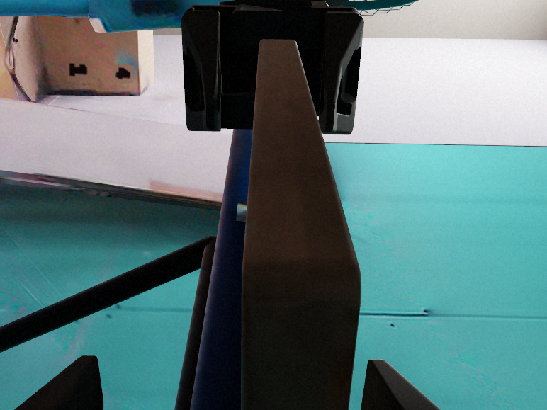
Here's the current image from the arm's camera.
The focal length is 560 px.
Can you tell how far the wooden cutting board at x=308, y=266 is from the camera? (Unit: cm) Round it.
8 centimeters
Can you see whether the spot at pixel x=108, y=15 or the spot at pixel x=194, y=268 is farther from the camera?
the spot at pixel x=108, y=15
How far from the camera would you say the spot at pixel x=155, y=270 is? (Unit: cm) Round it.
39 centimeters
Which of the two, the spot at pixel x=321, y=91 or the spot at pixel x=40, y=408, is further from the camera?
the spot at pixel x=321, y=91
What distance is the spot at pixel x=301, y=212 from the camera at? (Unit: cm) Round it.
9 centimeters
